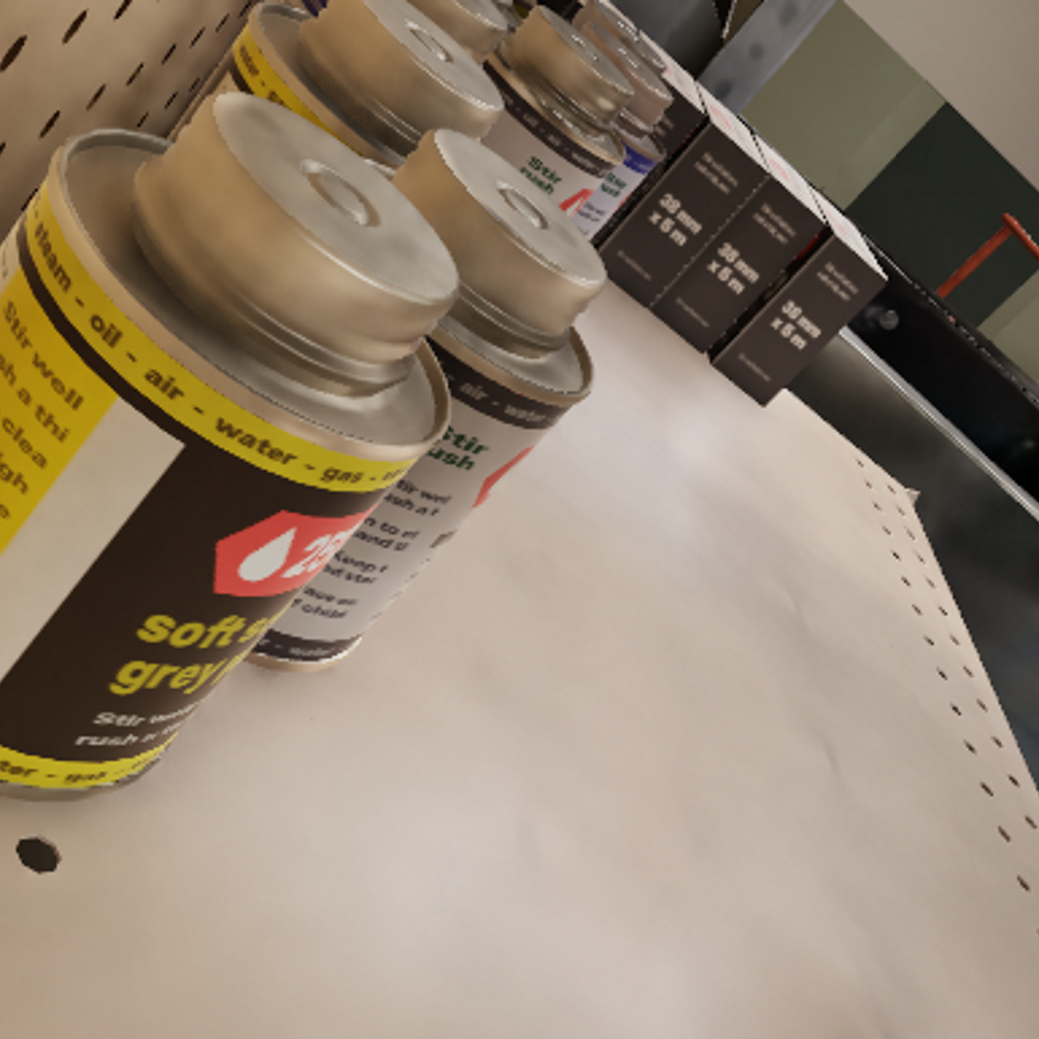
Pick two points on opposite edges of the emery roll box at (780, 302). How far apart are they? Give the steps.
True size ~ 10.6 cm
Edges: (717, 370), (853, 227)
Size in the image = sqrt((853 - 717)**2 + (370 - 227)**2) = 197 px
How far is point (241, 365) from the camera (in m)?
0.18
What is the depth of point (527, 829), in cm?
29.6
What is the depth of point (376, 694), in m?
0.29
